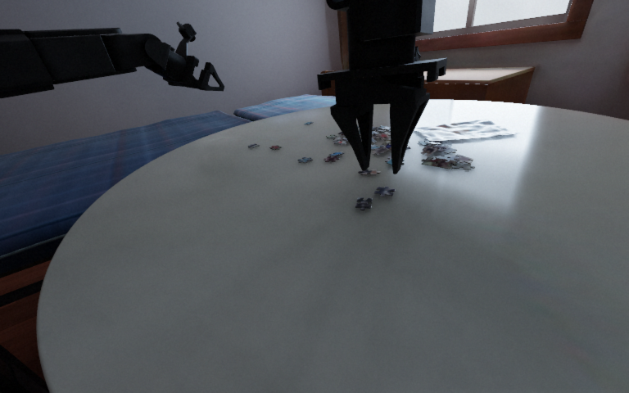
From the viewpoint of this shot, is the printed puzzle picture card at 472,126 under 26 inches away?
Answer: Yes.
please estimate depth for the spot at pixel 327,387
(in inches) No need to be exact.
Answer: 5 inches.
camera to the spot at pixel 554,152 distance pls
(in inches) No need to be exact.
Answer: 13 inches.
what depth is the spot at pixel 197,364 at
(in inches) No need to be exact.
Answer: 6 inches.
